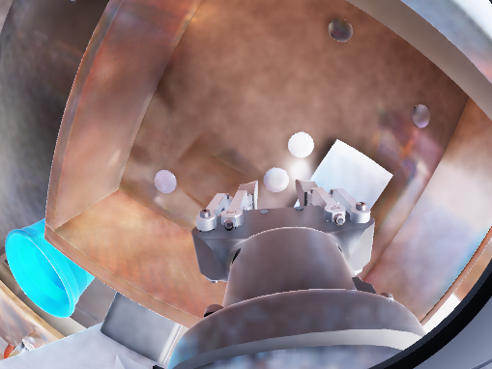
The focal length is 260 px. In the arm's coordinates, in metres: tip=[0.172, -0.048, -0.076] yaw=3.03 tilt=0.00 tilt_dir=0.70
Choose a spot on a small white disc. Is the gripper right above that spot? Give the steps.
Small white disc: at (273, 180)
Where the gripper would land: (276, 179)
Offset right in the picture ≈ -0.003 m
Offset up in the picture ≈ 0.000 m
Picture right, in the arm's axes = (cos(yaw), sin(yaw)) = (cos(3.03), sin(3.03)) = (-0.994, 0.111)
Picture up, in the arm's axes = (-sin(yaw), cos(yaw)) = (-0.111, -0.994)
Move = offset right × picture right + offset up × picture up = -0.003 × (-0.994, 0.111) + 0.000 × (-0.111, -0.994) = (0.003, 0.000) m
New position = tip + move = (0.172, -0.048) + (0.003, 0.000) = (0.175, -0.048) m
Length of the move = √(0.003² + 0.000²) = 0.003 m
Lined up (within 0.02 m)? 0.003 < 0.02, so yes
